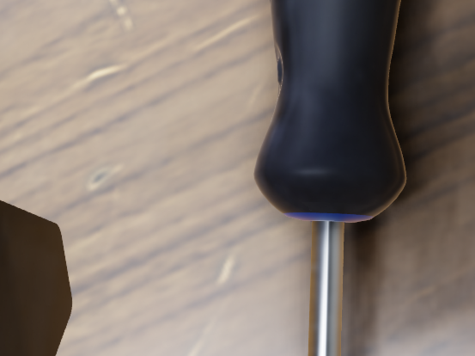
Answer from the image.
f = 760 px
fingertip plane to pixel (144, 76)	9.0 centimeters
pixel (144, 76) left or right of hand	left
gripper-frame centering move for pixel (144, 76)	left 3.7 centimeters and down 1.8 centimeters
